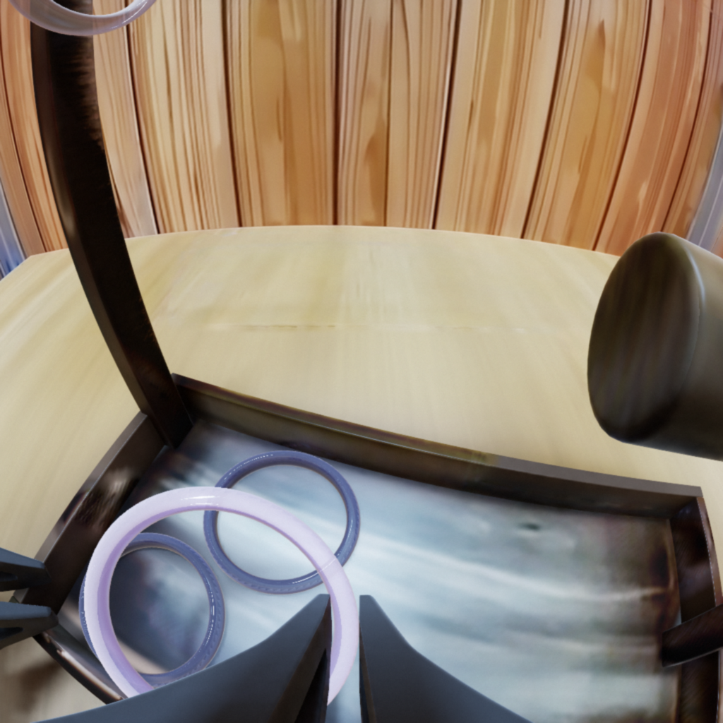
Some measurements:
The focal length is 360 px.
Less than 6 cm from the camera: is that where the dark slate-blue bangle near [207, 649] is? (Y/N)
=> N
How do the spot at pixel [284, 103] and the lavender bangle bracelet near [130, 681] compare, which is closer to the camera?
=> The lavender bangle bracelet near [130, 681]
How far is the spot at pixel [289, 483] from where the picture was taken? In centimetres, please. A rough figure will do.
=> 16 cm
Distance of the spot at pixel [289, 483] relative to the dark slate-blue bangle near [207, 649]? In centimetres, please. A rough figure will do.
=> 9 cm
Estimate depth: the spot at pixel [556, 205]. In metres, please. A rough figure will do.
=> 0.42 m
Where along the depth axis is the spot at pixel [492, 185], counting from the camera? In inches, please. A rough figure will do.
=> 16 in
